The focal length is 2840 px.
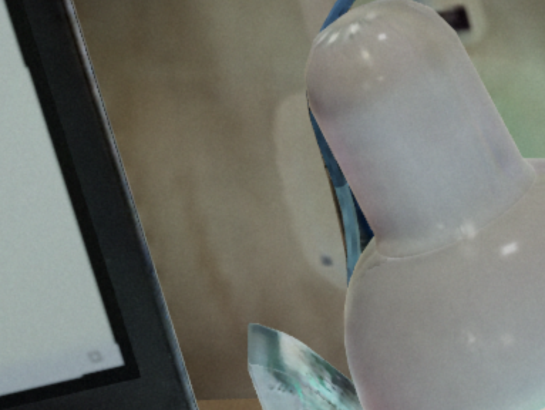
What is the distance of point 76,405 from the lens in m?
0.930

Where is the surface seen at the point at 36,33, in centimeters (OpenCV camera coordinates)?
(-7.3, -5.3, 87.5)

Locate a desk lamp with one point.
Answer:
(494, 239)

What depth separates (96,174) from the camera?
89.6 cm

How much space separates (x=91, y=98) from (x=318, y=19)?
214mm

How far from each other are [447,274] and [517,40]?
16.1 centimetres

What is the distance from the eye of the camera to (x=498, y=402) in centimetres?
92.3

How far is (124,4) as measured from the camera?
1.104 metres

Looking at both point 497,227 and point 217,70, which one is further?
point 217,70

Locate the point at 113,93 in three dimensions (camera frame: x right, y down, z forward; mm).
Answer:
(-63, -44, 1131)

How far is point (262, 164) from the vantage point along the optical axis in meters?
1.129

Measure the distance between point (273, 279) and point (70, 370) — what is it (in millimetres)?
247

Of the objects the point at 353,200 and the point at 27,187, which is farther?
the point at 353,200

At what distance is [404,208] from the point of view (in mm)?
937

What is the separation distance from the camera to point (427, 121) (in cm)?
92.6

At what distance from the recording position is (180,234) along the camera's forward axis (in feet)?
3.814

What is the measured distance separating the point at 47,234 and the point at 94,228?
1.5 centimetres

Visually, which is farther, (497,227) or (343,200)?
(343,200)
